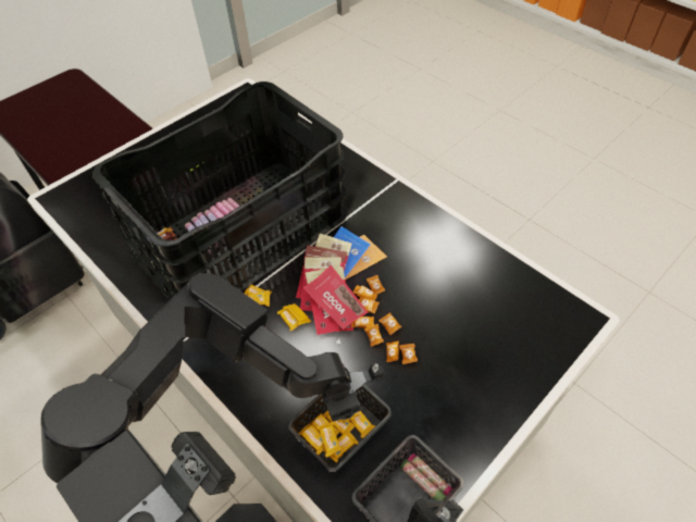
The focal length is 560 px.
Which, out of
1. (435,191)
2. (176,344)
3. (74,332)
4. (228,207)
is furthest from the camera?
(435,191)

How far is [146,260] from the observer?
151.4 centimetres

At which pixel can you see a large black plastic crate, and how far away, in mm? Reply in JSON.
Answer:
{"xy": [170, 261], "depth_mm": 1326}

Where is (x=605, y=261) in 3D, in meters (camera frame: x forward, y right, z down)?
(2.616, 1.203, 0.003)

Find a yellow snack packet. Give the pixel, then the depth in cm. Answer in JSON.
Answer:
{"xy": [330, 442], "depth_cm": 127.8}

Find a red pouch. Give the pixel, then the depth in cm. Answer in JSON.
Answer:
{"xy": [348, 305], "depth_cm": 149.2}

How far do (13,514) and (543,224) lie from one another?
2.531 m

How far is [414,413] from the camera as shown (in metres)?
1.342

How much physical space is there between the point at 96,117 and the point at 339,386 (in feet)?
5.447

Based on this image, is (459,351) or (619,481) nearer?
(459,351)

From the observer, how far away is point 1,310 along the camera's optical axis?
7.585 feet

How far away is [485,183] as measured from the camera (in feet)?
9.690

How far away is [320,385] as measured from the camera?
108.4 cm

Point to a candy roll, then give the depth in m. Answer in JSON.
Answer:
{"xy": [439, 482], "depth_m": 1.222}

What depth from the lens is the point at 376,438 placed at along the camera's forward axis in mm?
1307

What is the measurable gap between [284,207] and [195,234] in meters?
0.273

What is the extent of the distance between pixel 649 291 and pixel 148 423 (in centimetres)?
221.0

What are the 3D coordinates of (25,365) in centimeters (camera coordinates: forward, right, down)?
(235.0, -135.4, 44.1)

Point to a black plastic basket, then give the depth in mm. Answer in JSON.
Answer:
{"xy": [331, 464], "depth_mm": 1269}

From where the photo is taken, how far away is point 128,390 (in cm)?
87.6

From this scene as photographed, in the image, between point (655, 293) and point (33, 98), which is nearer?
point (33, 98)

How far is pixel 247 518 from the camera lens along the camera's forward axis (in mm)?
1732
